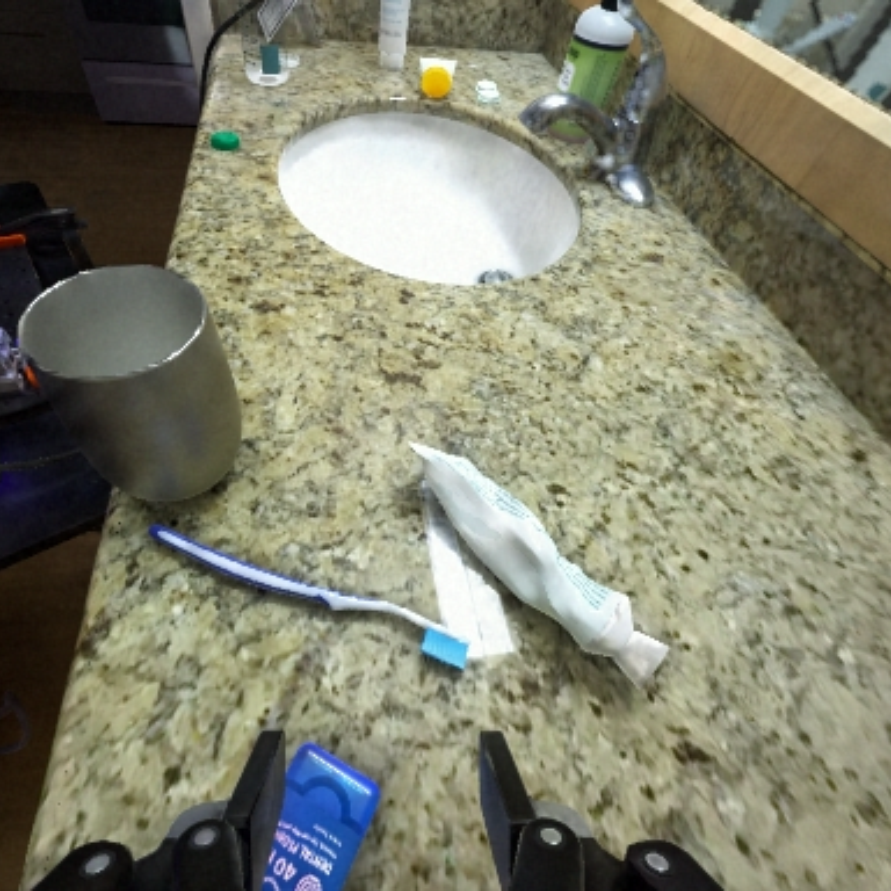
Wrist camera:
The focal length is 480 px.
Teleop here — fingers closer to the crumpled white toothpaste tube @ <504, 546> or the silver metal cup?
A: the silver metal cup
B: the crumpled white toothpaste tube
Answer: B
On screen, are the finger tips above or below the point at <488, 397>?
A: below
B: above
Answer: A
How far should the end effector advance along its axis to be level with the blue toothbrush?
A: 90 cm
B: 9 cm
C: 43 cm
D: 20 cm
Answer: B
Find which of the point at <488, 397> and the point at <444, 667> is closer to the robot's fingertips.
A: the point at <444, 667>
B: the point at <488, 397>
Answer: A
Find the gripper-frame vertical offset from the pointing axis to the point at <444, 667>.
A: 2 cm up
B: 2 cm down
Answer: B
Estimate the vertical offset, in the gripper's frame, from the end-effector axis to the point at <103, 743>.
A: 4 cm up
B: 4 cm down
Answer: B
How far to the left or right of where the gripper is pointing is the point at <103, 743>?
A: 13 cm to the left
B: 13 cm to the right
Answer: A
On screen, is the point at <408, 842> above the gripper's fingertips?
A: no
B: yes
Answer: A
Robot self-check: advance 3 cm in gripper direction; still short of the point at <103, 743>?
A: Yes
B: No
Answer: A
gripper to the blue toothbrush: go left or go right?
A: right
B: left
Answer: A
